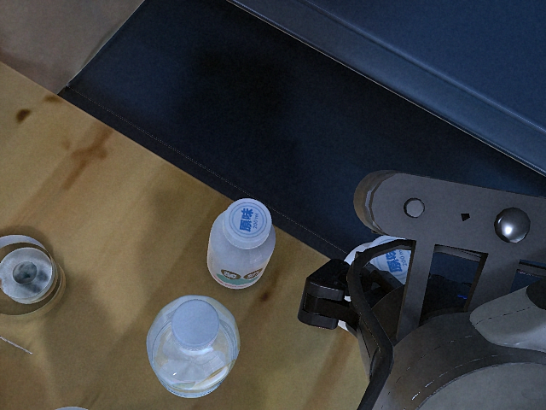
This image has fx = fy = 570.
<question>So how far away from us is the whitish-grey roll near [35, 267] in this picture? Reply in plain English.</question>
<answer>The camera is 543 mm from the whitish-grey roll near [35, 267].</answer>
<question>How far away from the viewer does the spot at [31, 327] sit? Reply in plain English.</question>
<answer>527 mm or so.</answer>
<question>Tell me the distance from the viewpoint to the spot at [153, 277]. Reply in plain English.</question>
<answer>Estimated at 560 mm.</answer>
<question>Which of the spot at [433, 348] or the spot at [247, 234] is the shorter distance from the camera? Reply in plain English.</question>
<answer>It's the spot at [433, 348].</answer>
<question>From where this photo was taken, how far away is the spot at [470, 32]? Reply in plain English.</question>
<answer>Roughly 458 mm.</answer>
